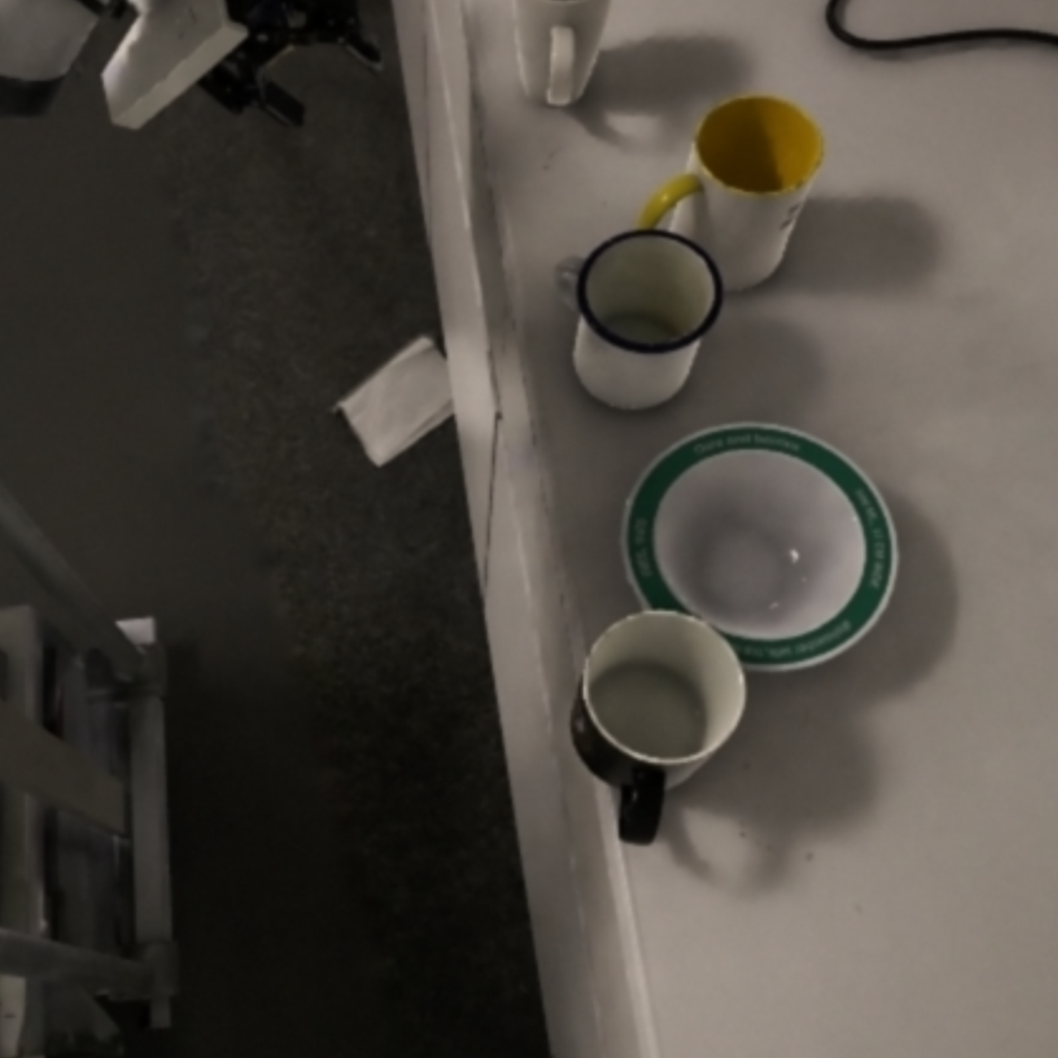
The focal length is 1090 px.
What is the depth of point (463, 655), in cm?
165.7
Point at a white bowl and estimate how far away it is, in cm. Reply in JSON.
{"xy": [786, 536], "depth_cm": 71.8}
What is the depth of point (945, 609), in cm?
70.5
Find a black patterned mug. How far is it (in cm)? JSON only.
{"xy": [660, 710], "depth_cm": 68.2}
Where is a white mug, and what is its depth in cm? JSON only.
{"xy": [761, 172], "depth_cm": 77.2}
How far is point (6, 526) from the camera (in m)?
1.07
